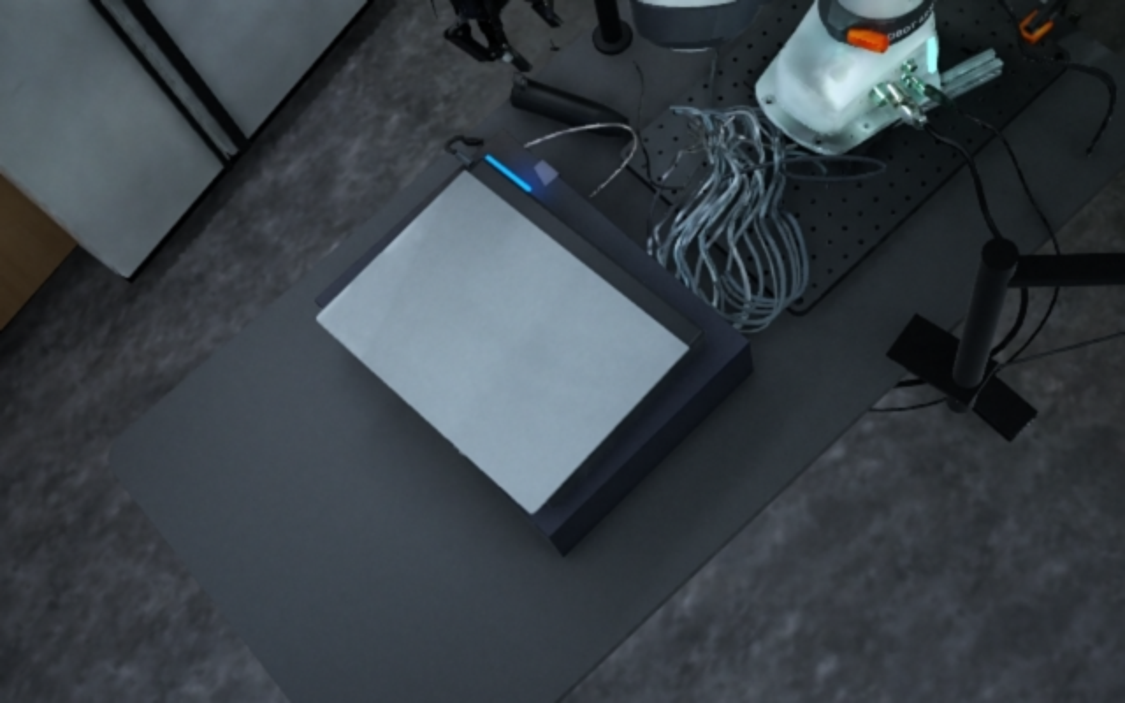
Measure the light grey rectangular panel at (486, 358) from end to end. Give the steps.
True size ≈ 26.6 cm
Endpoints: (430, 424), (589, 239)
Size in pixels = √((589 - 430)² + (424 - 239)²) = 244 px
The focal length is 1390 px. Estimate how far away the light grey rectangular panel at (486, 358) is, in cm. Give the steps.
Distance from the camera = focal length × true size / size in pixels = 1390 × 26.6 / 244 = 151.5 cm
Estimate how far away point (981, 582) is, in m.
2.39
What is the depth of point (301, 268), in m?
2.84
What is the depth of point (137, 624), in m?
2.64
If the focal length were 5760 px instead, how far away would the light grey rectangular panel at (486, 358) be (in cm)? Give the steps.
Distance from the camera = focal length × true size / size in pixels = 5760 × 26.6 / 244 = 627.9 cm
